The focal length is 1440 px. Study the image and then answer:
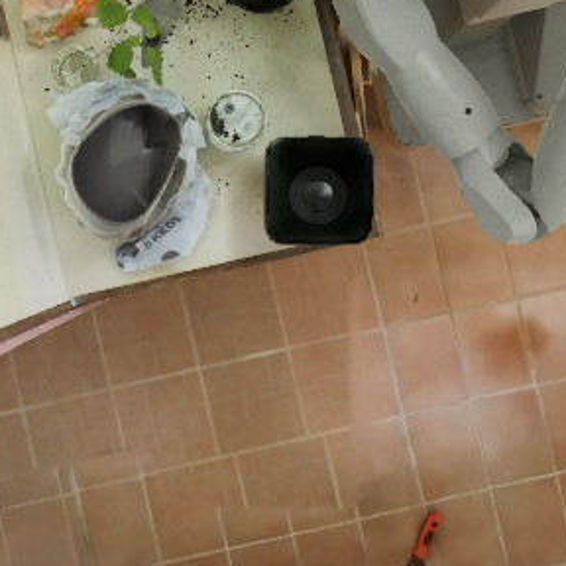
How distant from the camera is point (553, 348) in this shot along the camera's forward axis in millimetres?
3301

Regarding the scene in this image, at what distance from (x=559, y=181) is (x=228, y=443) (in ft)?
5.103

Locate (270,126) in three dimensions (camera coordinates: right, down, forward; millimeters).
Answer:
(-21, -257, 2353)

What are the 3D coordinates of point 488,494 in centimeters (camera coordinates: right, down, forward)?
(46.4, 47.6, 331.3)

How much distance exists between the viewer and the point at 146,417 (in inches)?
129.68

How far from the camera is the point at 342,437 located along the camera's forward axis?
3.302m

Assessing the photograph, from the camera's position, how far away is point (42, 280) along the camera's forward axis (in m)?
2.116

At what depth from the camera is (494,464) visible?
3310 mm

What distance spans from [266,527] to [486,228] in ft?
4.671

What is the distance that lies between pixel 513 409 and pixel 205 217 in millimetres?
1236

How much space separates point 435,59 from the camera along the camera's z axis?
1.973 metres

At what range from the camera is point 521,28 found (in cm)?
288.7

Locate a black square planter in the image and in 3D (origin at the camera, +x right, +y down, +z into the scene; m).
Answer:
(311,175), at (0.046, -0.175, 2.341)

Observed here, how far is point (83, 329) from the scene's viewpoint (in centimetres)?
328.3
